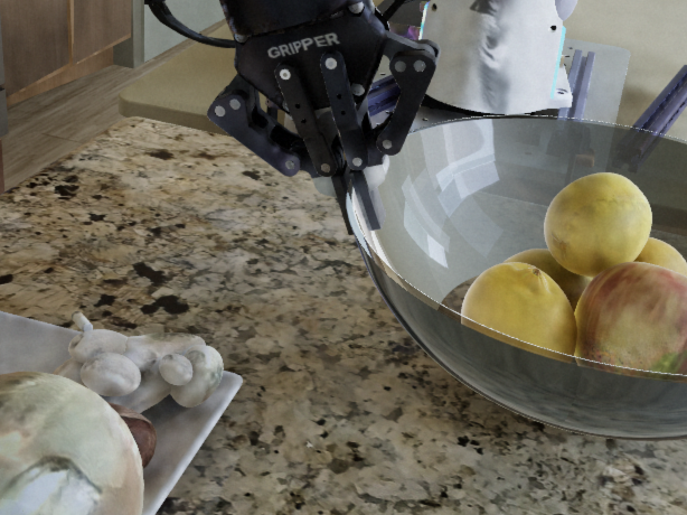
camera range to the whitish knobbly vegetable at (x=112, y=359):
50 centimeters
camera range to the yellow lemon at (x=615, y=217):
56 centimeters
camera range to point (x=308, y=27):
54 centimeters
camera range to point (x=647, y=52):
141 centimeters
